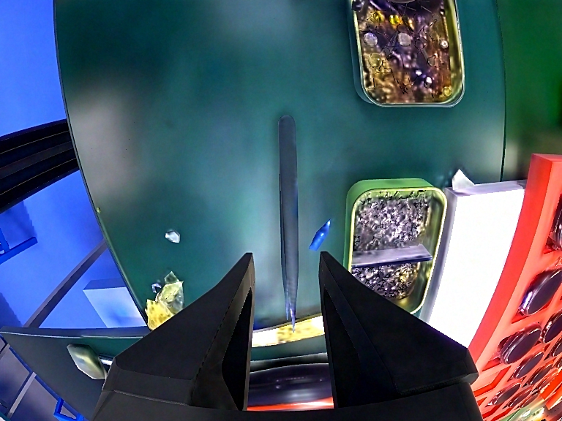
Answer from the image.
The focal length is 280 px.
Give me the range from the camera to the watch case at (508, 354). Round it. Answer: roughly 17 cm
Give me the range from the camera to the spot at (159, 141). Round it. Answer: roughly 14 cm
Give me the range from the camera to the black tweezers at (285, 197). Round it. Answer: roughly 15 cm
